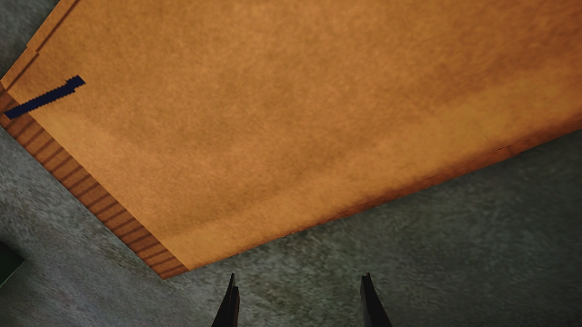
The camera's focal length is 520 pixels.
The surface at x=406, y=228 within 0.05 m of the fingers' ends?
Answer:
no
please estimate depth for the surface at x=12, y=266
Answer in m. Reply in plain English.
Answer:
Along the camera's viewing axis, the surface at x=12, y=266 is 0.416 m out.
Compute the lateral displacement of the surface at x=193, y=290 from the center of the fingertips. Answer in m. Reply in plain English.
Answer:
In the left-right direction, the surface at x=193, y=290 is displaced from the claw by 0.069 m left.
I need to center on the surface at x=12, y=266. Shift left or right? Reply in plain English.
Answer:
To reach the surface at x=12, y=266, the hand has to go left.
